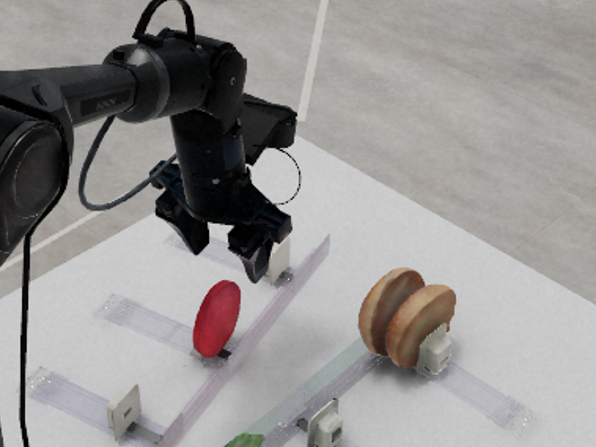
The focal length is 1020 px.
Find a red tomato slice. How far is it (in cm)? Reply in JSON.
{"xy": [217, 309], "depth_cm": 101.9}
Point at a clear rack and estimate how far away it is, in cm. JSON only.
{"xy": [77, 403], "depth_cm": 100.6}
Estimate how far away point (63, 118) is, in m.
0.607
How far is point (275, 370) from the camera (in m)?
1.041
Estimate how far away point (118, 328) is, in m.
1.093
